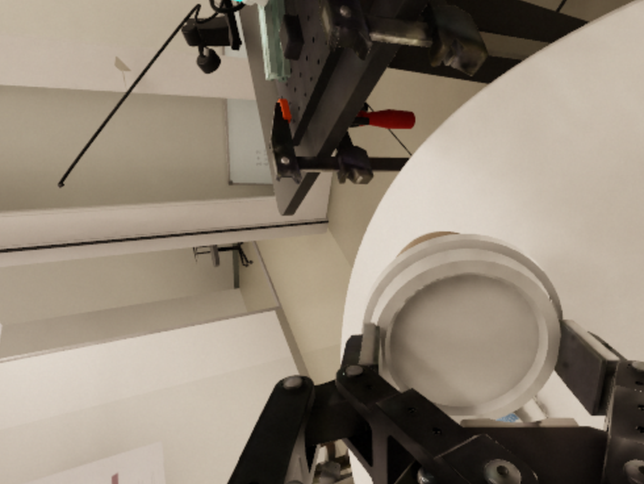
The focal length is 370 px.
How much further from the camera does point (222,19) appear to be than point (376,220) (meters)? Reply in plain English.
It's 0.331 meters deeper.

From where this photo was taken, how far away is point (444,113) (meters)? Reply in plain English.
That's 1.418 meters.

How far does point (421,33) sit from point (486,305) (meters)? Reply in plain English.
Close to 0.249 meters.

